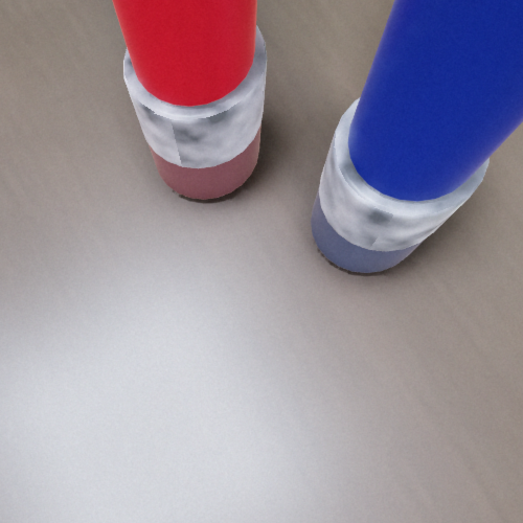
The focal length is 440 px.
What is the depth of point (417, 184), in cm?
5.5
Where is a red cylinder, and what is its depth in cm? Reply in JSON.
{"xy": [184, 155], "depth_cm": 7.4}
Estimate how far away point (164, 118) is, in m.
0.066
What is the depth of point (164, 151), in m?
0.075
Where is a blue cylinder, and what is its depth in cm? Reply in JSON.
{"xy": [396, 226], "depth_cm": 6.3}
